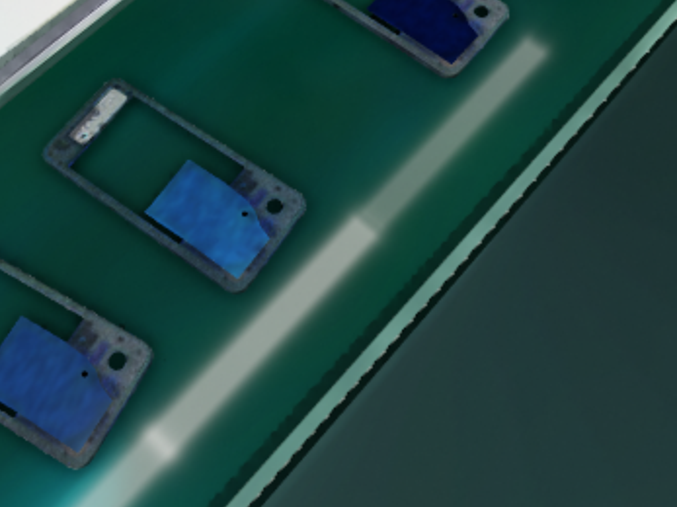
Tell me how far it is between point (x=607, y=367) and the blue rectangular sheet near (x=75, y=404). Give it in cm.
29.6
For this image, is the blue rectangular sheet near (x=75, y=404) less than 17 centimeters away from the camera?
no
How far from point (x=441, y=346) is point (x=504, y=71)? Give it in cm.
20.4
